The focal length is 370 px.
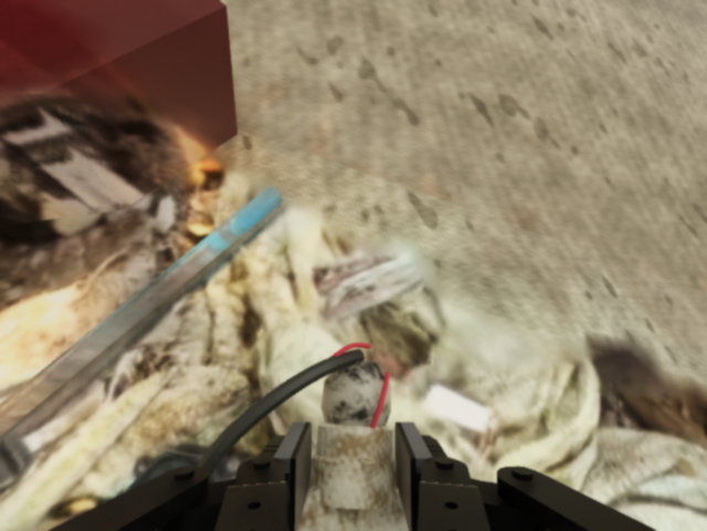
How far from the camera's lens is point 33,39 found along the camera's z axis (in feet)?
0.554

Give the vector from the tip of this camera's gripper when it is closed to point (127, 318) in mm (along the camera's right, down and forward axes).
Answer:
(-145, -35, 104)

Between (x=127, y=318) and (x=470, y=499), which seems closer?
(x=470, y=499)

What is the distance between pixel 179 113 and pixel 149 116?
0.87 inches

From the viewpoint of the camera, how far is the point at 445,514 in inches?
2.62

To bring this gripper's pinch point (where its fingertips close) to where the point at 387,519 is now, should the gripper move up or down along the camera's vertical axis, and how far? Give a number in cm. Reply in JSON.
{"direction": "down", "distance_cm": 1.8}

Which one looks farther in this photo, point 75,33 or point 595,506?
point 75,33

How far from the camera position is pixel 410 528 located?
0.346 feet

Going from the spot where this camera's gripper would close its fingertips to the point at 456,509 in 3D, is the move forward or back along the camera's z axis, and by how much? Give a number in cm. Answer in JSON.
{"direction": "back", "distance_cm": 6.7}

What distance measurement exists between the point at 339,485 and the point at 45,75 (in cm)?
21.4

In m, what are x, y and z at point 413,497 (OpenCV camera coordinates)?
(0.017, 0.065, 0.105)

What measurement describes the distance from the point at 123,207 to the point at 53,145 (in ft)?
0.240

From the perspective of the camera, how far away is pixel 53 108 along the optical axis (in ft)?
0.585

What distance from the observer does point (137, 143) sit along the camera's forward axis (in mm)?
234

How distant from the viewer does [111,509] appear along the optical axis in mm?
78

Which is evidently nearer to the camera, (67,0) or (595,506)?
(595,506)

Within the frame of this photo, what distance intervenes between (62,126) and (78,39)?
0.042 metres

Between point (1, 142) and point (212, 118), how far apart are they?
123mm

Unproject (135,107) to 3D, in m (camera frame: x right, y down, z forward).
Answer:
(-0.126, -0.091, 0.214)

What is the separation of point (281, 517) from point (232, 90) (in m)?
0.275

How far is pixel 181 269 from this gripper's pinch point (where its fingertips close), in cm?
18.0

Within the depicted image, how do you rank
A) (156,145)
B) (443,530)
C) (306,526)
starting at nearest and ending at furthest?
(443,530) < (306,526) < (156,145)

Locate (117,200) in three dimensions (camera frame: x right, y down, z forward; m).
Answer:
(-0.164, -0.045, 0.258)

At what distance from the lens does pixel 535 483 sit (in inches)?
3.49

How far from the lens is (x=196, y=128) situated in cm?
26.8

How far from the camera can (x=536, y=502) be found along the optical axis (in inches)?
3.20

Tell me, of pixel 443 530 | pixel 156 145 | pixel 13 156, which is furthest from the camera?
pixel 156 145
